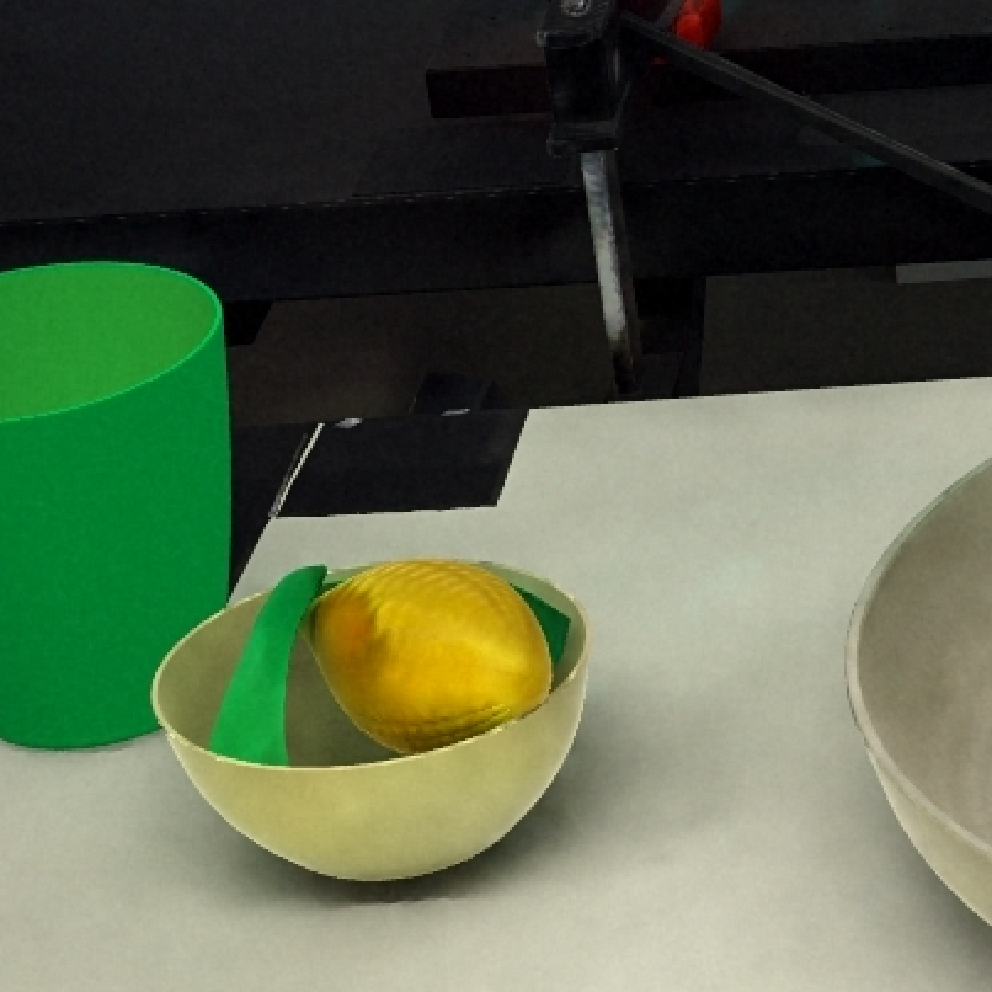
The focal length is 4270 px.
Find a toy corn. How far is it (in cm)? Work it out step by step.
Location: (496, 641)
Opposite edges: (236, 669), (563, 651)
Apparent size = √((563 - 236)² + (669 - 651)²) = 327 px
Physical size ≈ 6.2 cm
Distance = focal length × physical size / apparent size = 4270 × 6.2 / 327 = 81.0 cm
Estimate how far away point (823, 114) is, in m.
0.98
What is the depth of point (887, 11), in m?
1.04
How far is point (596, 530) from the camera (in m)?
0.92
